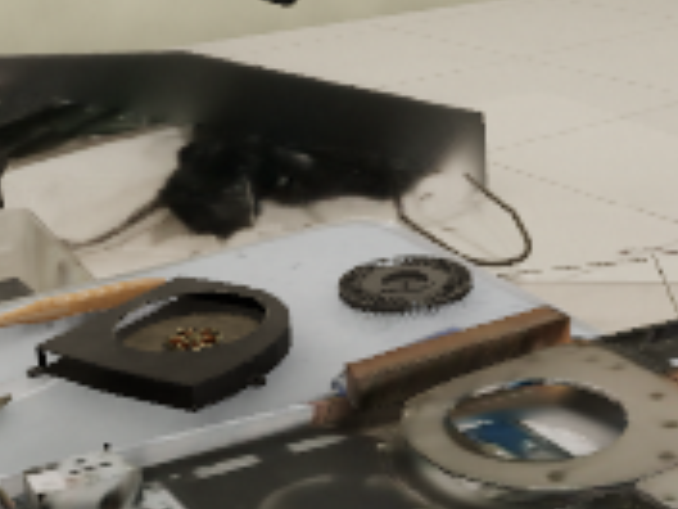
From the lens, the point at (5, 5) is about 2395 mm away.
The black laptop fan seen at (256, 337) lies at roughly 532 mm from the camera.
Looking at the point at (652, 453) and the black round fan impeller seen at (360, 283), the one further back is the black round fan impeller seen at (360, 283).
